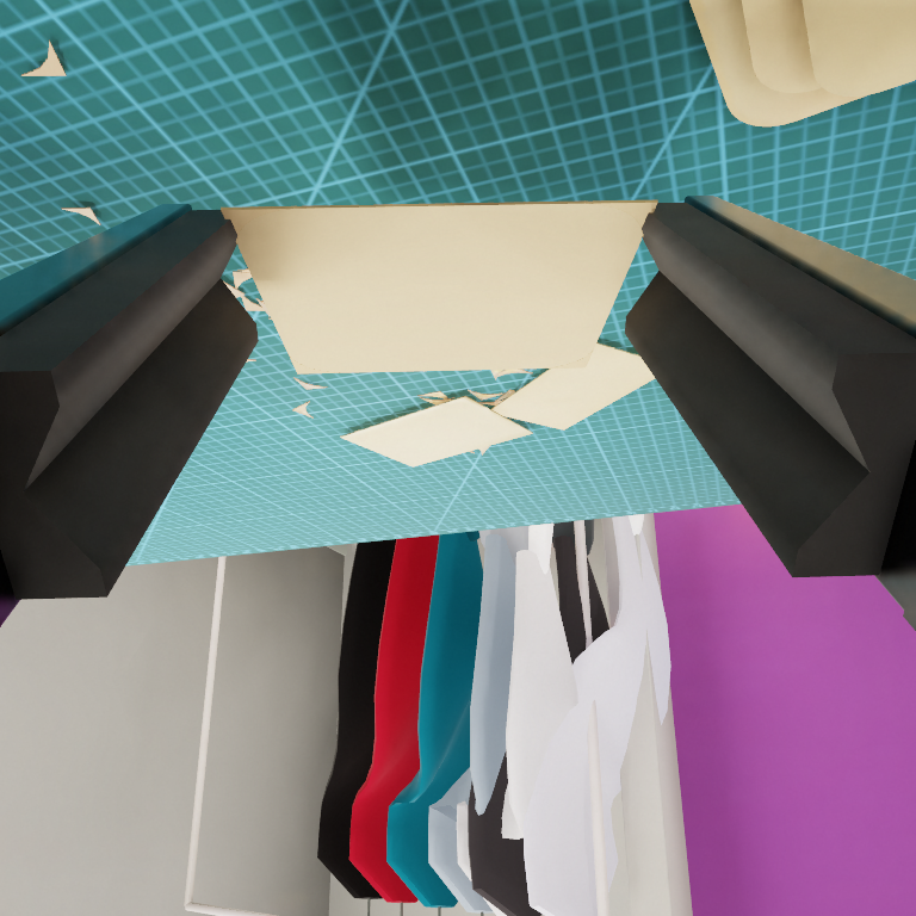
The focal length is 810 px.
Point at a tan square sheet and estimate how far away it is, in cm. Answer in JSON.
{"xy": [358, 289], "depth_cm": 13.2}
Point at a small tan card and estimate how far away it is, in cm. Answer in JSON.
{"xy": [457, 415], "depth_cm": 27.0}
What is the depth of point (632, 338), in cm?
12.4
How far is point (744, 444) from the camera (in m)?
0.082
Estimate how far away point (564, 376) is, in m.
0.245
